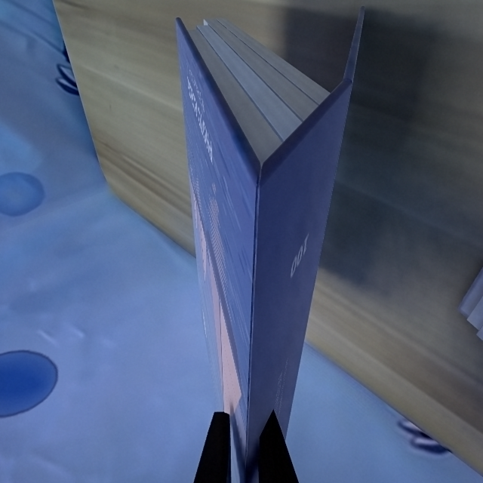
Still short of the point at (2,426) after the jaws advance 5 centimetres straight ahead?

Yes.

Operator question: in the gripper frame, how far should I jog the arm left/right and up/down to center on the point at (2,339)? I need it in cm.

Aligning the claw with the point at (2,339) in the gripper's own frame takes 21.7 centimetres to the left and 10.8 centimetres down.

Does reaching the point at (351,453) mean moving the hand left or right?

right

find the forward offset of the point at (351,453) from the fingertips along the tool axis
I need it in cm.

11.5 centimetres along the approach axis.

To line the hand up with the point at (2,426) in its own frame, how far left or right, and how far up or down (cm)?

Go 18.1 centimetres to the left and 13.3 centimetres down.

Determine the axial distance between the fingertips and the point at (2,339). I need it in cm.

19.1 centimetres more.

